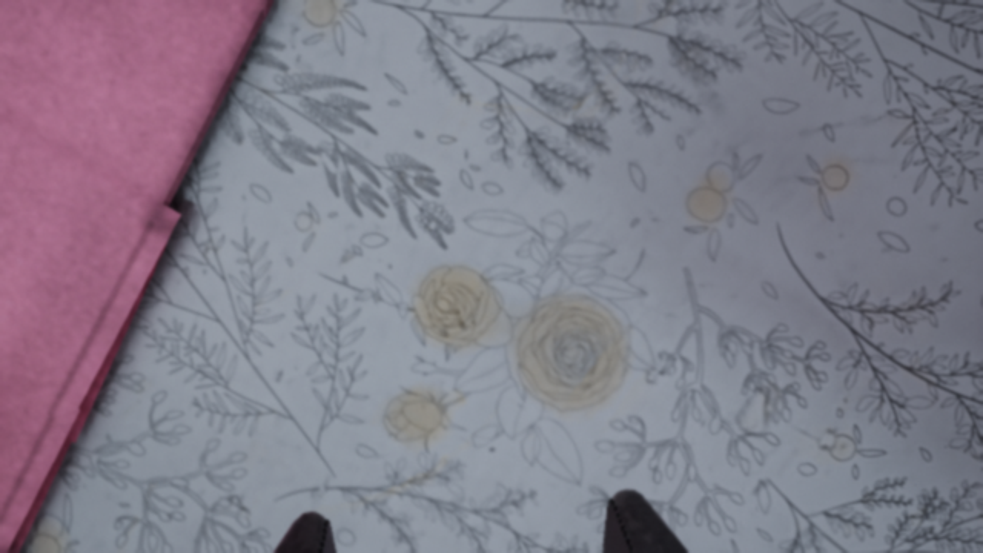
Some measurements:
How much do the fingers need to go left or right to get in line with the surface at (800,526)?
A: left: 11.4 centimetres
B: right: 11.4 centimetres
B
Teleop check — nudging the hand 4 centimetres forward, would it still be short of the surface at (800,526)?
A: Yes
B: No
A
How far laterally do the gripper fingers have to travel to be aligned with the surface at (415,140)?
left: 1.2 centimetres
